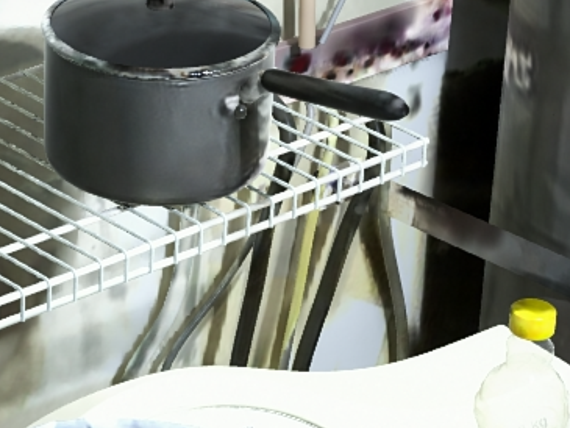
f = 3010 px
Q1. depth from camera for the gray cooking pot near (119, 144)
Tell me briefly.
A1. Close to 7.7 ft.

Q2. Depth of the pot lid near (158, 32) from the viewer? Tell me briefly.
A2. Looks like 7.7 ft.

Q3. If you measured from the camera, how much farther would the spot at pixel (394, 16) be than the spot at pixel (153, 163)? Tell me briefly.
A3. I'd say 1.9 ft.

